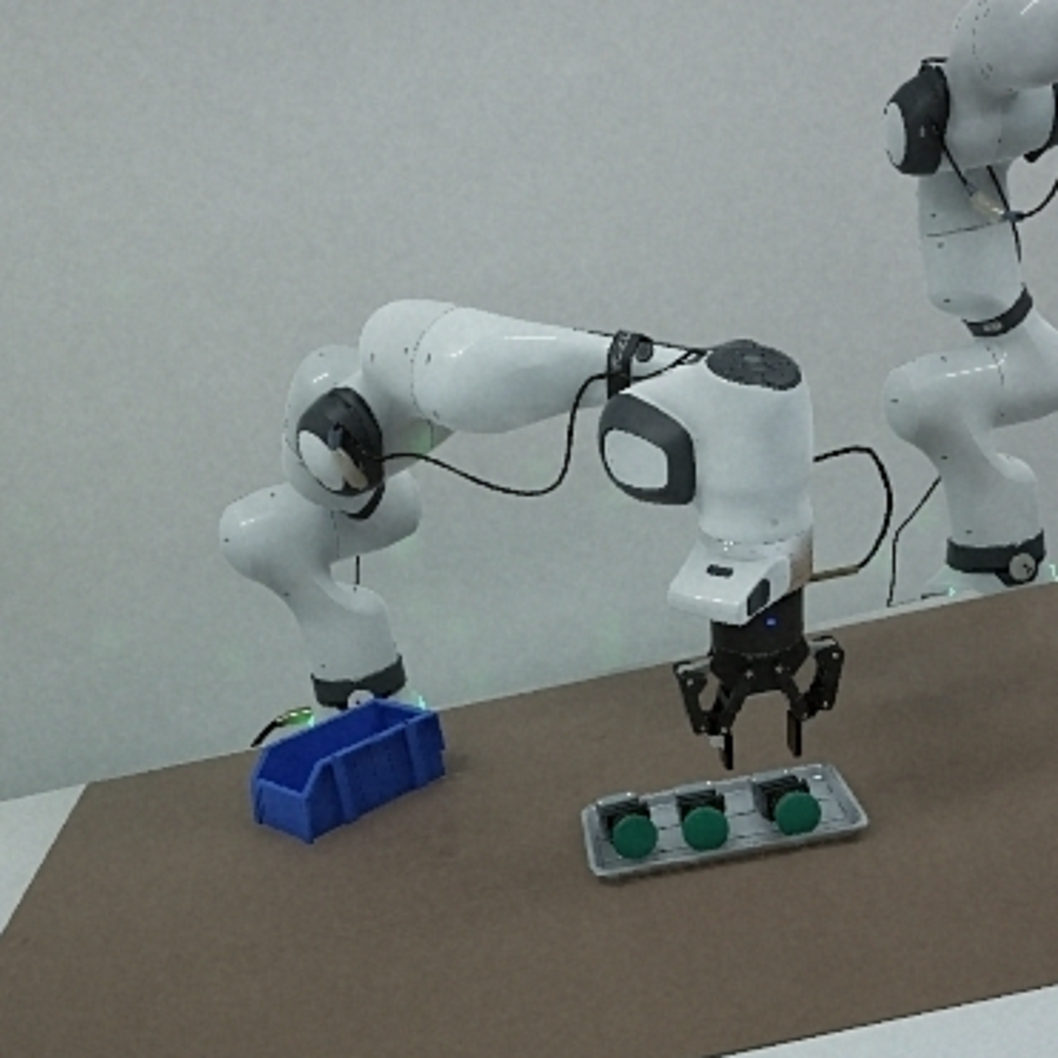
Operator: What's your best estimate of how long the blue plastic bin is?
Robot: about 0.21 m
